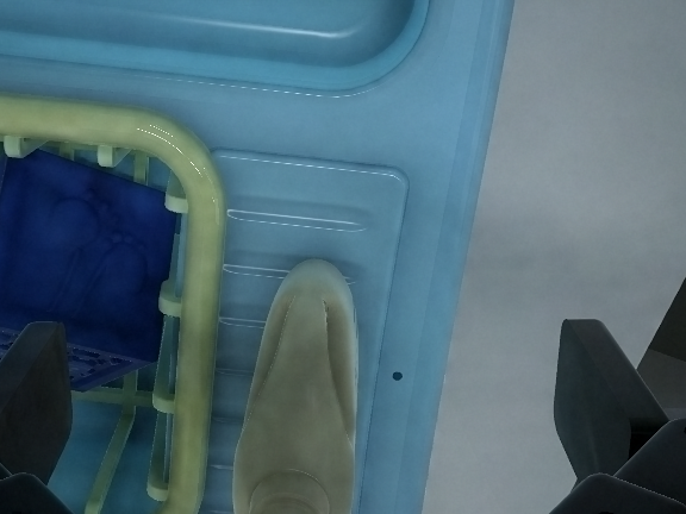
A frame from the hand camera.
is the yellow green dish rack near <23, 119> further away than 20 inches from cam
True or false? False.
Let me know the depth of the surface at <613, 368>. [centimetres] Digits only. 14.4
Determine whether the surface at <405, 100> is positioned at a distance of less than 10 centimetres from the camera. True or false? False.
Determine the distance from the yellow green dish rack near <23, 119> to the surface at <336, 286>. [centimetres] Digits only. 9.3
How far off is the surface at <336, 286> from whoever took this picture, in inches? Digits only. 9.7
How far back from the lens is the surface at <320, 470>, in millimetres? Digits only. 207
